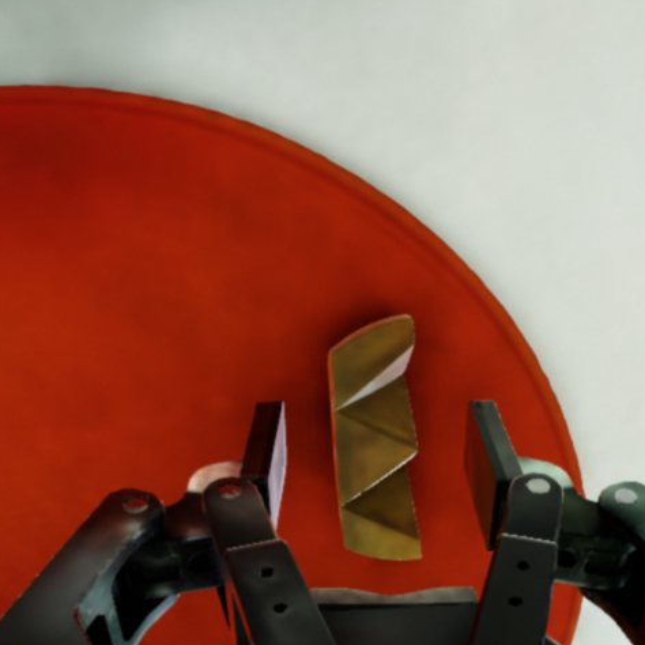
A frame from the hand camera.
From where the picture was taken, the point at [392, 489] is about 20.7 cm away.
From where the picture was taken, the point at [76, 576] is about 11.7 cm away.
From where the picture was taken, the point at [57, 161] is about 18.4 cm away.
